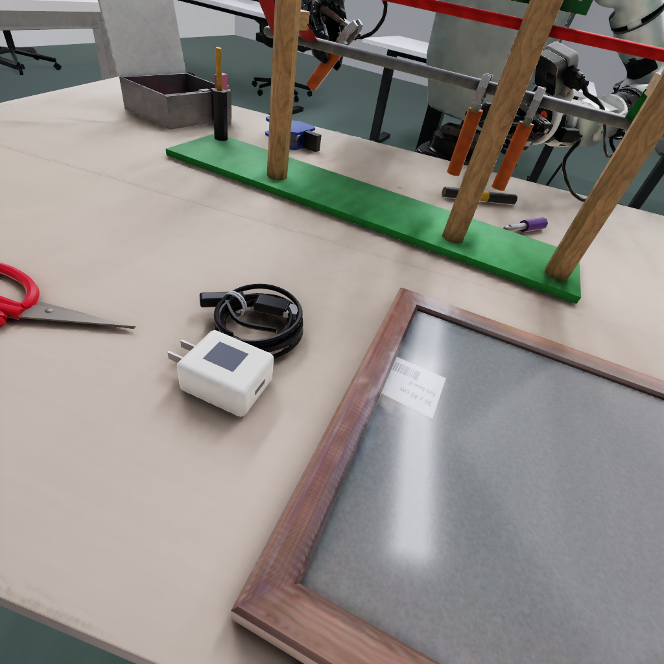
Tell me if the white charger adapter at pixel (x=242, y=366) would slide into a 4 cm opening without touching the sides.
no
